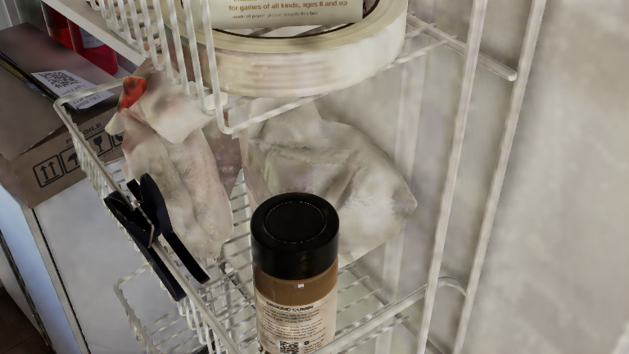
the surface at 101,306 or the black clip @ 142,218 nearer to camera The black clip @ 142,218
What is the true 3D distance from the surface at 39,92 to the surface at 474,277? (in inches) 43.5 inches
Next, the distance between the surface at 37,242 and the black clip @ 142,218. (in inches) 40.2 inches
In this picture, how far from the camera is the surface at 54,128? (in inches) 45.4 inches
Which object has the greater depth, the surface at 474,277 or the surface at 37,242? The surface at 37,242
